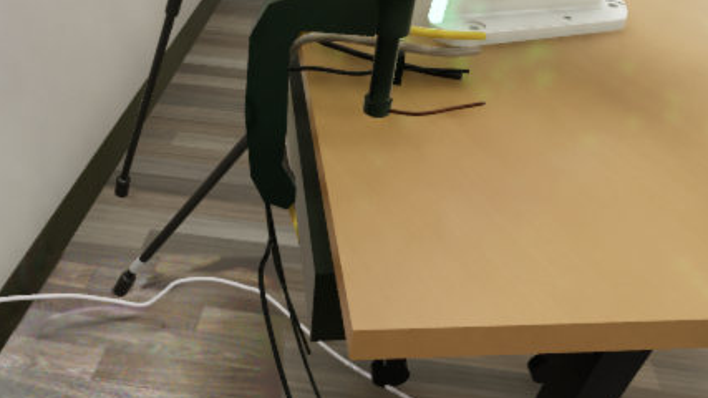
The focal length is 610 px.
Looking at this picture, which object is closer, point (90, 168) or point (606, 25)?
point (606, 25)

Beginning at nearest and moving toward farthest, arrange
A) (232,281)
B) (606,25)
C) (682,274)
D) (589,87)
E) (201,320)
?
(682,274)
(589,87)
(606,25)
(201,320)
(232,281)

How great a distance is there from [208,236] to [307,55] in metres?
1.027

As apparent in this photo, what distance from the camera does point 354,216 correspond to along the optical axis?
0.929 feet

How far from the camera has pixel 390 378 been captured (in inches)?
43.11

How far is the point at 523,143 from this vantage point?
1.124 ft

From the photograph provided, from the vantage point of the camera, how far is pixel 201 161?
1.588 m

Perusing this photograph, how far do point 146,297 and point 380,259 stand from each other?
3.497ft

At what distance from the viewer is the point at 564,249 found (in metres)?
0.276

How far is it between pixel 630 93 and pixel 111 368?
39.32 inches

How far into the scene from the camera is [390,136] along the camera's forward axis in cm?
33.9

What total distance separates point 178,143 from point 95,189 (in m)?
0.288

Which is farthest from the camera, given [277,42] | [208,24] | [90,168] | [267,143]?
[208,24]

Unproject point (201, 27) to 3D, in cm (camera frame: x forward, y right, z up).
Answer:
(217.9, -55.2, 61.9)

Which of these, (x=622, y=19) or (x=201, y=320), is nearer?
(x=622, y=19)

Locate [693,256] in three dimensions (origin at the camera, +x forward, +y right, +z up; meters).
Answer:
(0.279, 0.152, -0.026)

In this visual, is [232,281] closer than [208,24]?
Yes

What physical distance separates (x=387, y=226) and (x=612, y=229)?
0.106 metres

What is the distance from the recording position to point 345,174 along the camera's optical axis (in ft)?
1.011

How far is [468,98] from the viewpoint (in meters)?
0.378

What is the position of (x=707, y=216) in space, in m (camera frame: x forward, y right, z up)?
(0.302, 0.171, -0.009)

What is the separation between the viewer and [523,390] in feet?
3.734

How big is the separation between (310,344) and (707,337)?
3.177ft
